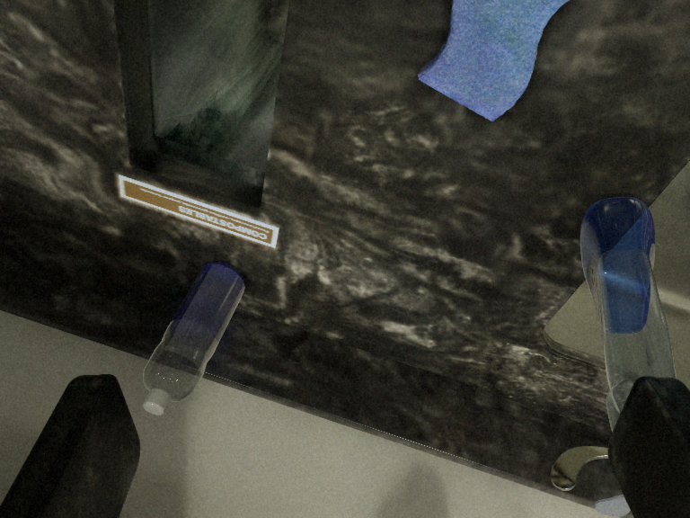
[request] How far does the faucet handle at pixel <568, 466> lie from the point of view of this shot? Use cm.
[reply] Looks like 63.5 cm.
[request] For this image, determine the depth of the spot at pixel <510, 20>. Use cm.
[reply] It's about 36.5 cm away.
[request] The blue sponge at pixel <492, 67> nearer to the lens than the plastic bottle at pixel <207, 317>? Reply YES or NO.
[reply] YES
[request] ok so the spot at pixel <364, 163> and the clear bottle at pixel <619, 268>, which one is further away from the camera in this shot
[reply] The spot at pixel <364, 163>, I'd say.
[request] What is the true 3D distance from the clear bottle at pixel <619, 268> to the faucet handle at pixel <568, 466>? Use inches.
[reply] roughly 13.1 in
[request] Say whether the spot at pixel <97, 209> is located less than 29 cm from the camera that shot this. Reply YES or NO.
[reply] NO
